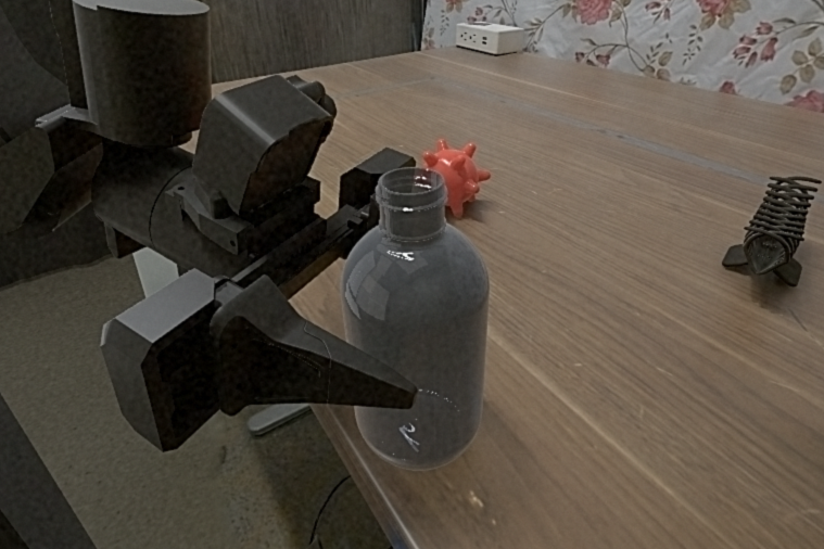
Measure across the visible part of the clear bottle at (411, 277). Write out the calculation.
Physical span ≈ 13.2 cm
Edge pixels: (395, 169), (440, 466)
Span in the image = sqrt((440 - 395)^2 + (466 - 169)^2) = 300 px
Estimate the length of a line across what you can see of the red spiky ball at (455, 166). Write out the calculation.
Physical span ≈ 6.3 cm
Edge pixels: (439, 139), (474, 198)
Span in the image = sqrt((474 - 439)^2 + (198 - 139)^2) = 69 px
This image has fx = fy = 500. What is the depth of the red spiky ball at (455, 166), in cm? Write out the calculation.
Distance = focal length * physical span / span in the image = 500 * 6.3 / 69 = 45.7 cm
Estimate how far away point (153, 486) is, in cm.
117.5
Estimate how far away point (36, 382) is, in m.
1.472
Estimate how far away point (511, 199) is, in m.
0.474
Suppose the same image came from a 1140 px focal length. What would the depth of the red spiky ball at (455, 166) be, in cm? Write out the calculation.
Distance = focal length * physical span / span in the image = 1140 * 6.3 / 69 = 104.1 cm
